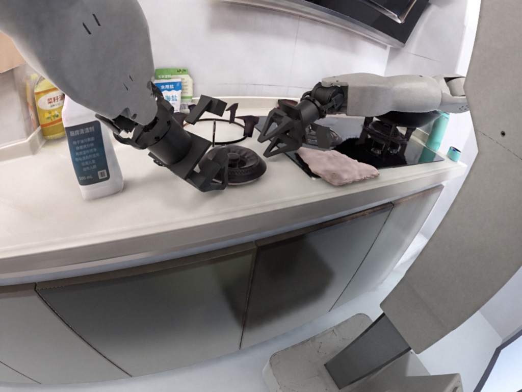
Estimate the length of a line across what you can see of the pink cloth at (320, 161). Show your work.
Physical size ~ 17.1 cm
Opposite edges: (296, 152), (363, 179)
Size in the image = sqrt((363 - 296)**2 + (179 - 152)**2) = 72 px
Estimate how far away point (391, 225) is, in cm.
75.5
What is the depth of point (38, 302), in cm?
30.0
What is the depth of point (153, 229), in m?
0.323
